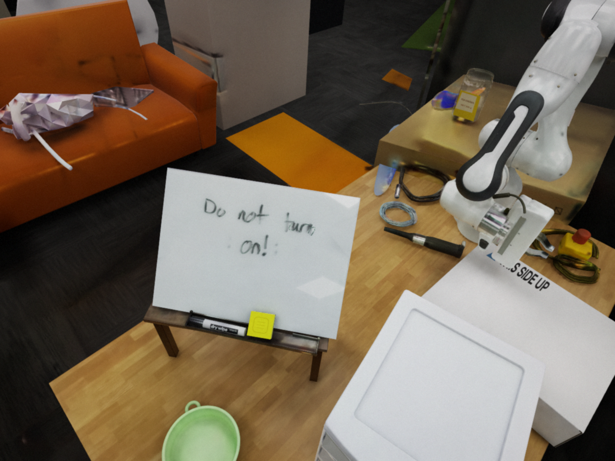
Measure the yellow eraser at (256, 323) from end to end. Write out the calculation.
Real size ≈ 5.2 cm
Edges: (248, 322), (273, 327)
Apparent size = √((273 - 248)² + (327 - 322)²) = 25 px
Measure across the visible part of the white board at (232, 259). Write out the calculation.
Real size ≈ 40.1 cm
Edges: (158, 248), (346, 278)
Apparent size = √((346 - 158)² + (278 - 248)²) = 190 px
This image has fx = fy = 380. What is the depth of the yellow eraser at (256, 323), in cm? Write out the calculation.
Distance from the camera = focal length × real size / apparent size = 380 × 5.2 / 25 = 79.0 cm
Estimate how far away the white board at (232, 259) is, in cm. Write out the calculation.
Distance from the camera = focal length × real size / apparent size = 380 × 40.1 / 190 = 80.2 cm
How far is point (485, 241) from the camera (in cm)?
97.8
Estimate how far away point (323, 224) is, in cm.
76.0
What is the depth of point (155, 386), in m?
0.896
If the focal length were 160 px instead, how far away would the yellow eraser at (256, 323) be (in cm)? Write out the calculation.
Distance from the camera = focal length × real size / apparent size = 160 × 5.2 / 25 = 33.3 cm
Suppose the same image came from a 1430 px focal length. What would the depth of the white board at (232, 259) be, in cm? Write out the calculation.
Distance from the camera = focal length × real size / apparent size = 1430 × 40.1 / 190 = 301.8 cm
